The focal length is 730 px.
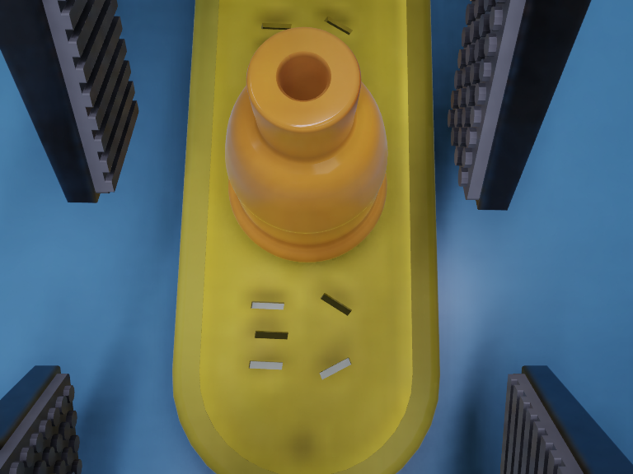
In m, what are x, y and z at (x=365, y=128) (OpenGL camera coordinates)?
(0.008, 0.019, -0.126)

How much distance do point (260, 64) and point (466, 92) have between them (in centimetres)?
3.2

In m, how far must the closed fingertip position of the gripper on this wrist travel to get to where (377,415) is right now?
0.018

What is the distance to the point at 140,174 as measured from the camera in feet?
0.645

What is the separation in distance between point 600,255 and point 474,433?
2.24 inches

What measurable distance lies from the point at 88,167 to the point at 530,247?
0.121 meters

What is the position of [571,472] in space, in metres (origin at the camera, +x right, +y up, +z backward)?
(0.036, -0.034, -0.105)

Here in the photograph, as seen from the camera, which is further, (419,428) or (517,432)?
(419,428)

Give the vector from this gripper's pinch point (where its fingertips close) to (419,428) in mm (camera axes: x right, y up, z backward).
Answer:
(26, -8, -2)

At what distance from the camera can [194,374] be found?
154 millimetres

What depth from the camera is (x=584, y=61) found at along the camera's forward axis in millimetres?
205

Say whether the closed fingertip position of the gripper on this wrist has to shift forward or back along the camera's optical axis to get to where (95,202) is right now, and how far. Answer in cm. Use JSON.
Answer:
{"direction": "back", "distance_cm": 3.1}

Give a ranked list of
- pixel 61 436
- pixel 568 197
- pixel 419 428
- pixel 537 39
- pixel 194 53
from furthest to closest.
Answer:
pixel 568 197 → pixel 194 53 → pixel 419 428 → pixel 61 436 → pixel 537 39

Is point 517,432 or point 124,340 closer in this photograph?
point 517,432

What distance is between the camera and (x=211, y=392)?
6.03 inches

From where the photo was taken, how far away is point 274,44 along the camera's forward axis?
0.369 ft

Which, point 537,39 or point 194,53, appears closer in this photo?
point 537,39

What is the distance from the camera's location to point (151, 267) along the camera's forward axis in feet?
0.624

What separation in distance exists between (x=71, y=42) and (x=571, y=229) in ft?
0.459

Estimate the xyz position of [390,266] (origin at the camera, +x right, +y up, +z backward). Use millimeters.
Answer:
(16, -6, -160)

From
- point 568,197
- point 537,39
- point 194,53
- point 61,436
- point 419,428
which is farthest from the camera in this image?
point 568,197

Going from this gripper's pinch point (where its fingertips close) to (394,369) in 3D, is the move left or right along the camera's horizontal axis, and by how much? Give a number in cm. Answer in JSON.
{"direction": "right", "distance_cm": 2.1}

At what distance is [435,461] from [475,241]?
57 millimetres

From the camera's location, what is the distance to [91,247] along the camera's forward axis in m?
0.192

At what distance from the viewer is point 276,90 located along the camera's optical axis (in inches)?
4.35

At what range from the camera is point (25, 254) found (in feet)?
0.627

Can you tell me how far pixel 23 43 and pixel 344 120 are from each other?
46 millimetres
